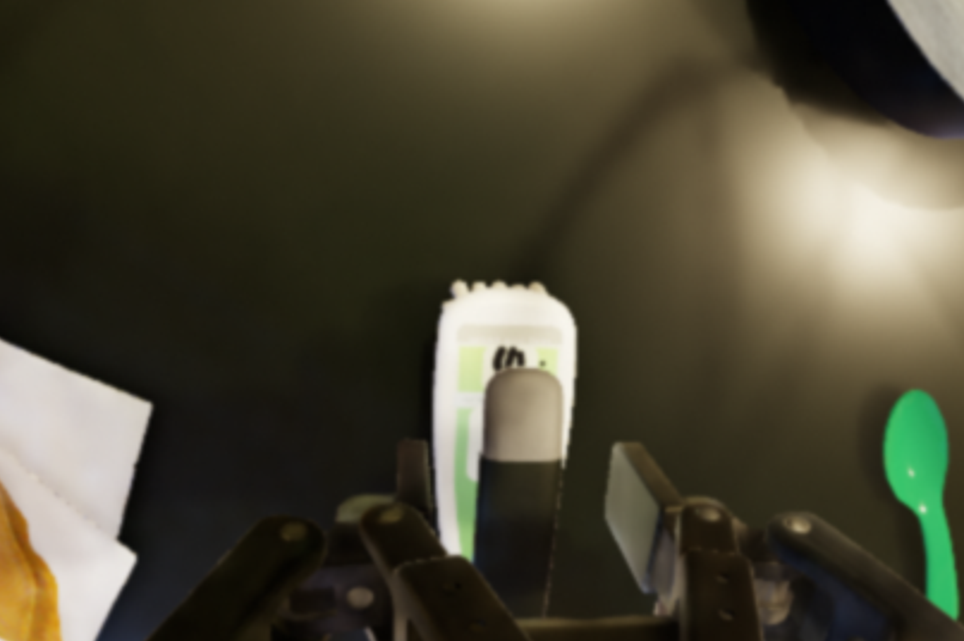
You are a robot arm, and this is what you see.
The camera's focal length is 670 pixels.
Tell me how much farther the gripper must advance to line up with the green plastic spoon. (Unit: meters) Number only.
0.045
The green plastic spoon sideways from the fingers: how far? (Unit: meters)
right by 0.173
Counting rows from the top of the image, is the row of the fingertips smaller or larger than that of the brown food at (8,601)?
smaller
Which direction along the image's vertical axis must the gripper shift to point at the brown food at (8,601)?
down
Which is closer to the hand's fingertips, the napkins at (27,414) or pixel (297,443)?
pixel (297,443)
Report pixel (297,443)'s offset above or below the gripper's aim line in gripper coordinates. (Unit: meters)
down by 0.013
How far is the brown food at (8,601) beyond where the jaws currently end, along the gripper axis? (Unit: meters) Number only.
0.030
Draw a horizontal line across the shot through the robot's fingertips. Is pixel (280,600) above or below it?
below
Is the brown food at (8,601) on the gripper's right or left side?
left
